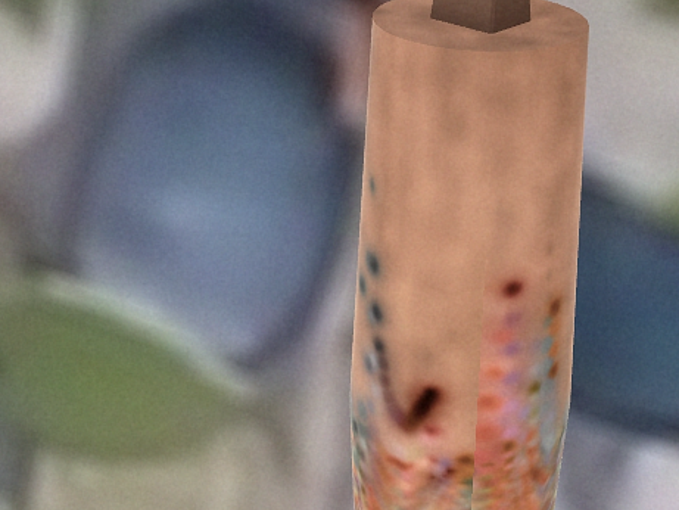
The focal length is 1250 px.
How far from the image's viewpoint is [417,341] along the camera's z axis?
13.1 cm

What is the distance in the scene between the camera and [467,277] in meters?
0.127

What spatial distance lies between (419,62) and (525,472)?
48 mm

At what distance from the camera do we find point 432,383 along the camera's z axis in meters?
0.133

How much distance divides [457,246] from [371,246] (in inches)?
0.43

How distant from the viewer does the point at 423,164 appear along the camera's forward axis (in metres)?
0.123

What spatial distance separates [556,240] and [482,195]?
0.011 metres

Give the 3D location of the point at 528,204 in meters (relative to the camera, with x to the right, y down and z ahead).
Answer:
(0.019, -0.005, 0.124)

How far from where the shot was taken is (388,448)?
139 millimetres

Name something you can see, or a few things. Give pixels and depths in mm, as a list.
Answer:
- chisel (492, 473): 137 mm

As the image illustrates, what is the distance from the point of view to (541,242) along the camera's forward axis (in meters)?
0.127

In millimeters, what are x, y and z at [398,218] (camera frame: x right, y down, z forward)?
(6, -4, 128)

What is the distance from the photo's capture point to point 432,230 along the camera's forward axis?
0.126 m

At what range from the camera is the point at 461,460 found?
136 millimetres
